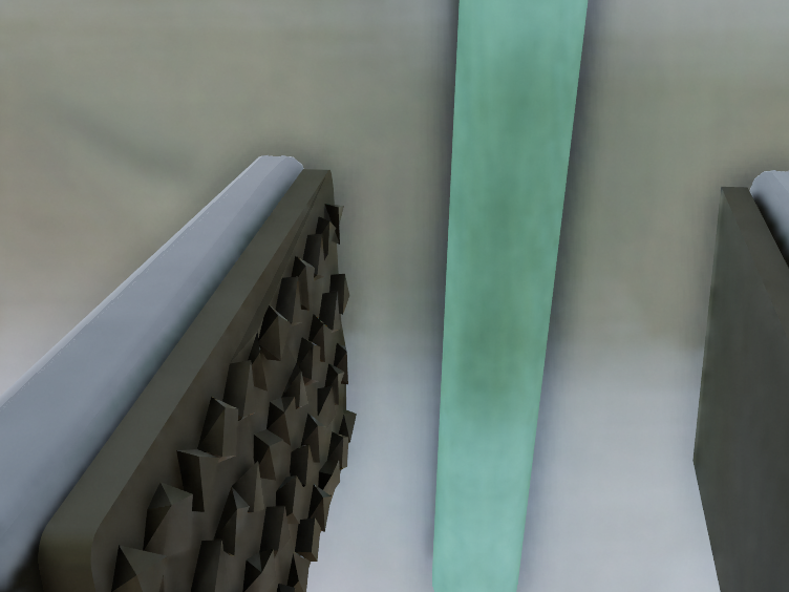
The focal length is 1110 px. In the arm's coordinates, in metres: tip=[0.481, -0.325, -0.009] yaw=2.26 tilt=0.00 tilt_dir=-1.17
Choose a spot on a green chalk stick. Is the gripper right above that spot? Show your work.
Green chalk stick: pixel (487, 442)
Spot straight below the gripper: (527, 280)
Error right in the picture: about -0.003 m
Error up in the picture: about -0.016 m
Picture right, in the arm's axes = (cos(yaw), sin(yaw)) = (cos(2.26), sin(2.26)) = (-0.636, 0.772)
Picture up, in the arm's axes = (-sin(yaw), cos(yaw)) = (-0.772, -0.636)
Move = error right * picture right + error up * picture up = -0.003 * (-0.636, 0.772) + (-0.016) * (-0.772, -0.636) = (0.014, 0.008) m
Goal = tip + move = (0.481, -0.325) + (0.014, 0.008) = (0.495, -0.317) m
Length of the move = sqrt(0.014^2 + 0.008^2) = 0.016 m
Lined up (within 0.02 m)? 0.016 < 0.02, so yes
